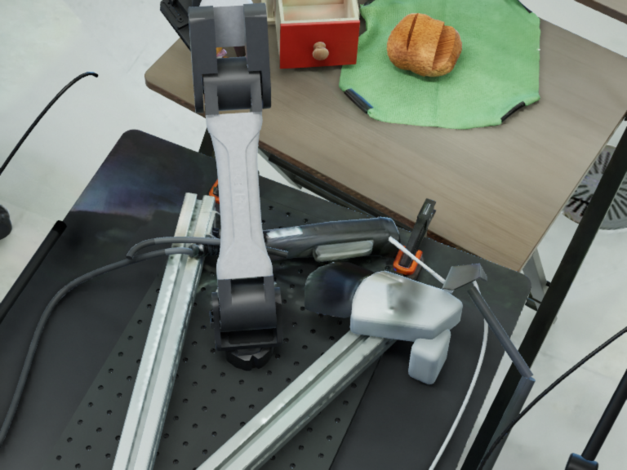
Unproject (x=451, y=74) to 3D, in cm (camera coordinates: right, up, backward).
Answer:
(20.6, 23.9, -193.2)

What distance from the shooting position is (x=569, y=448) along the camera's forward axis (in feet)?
7.760

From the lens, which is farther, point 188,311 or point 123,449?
point 188,311

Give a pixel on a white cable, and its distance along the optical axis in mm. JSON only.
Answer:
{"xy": [475, 375], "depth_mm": 1550}

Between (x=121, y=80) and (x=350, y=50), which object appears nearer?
(x=350, y=50)

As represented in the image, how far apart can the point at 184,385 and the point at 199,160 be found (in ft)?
1.172

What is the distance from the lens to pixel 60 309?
1.644 m

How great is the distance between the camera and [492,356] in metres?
1.622

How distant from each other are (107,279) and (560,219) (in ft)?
4.147

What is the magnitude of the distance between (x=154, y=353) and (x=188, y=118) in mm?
1317

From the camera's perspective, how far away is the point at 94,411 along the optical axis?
5.084 feet

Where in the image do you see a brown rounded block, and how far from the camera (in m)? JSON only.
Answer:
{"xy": [411, 46], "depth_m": 1.881}

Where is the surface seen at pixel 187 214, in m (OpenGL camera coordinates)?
(-0.163, 0.027, -1.670)

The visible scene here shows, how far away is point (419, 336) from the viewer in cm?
155.2

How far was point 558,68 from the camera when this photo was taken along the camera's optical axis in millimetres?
1949

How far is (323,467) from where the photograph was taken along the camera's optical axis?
59.68 inches

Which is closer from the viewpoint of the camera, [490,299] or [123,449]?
[123,449]

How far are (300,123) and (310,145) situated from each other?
0.141 feet

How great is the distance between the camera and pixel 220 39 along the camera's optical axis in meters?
1.529
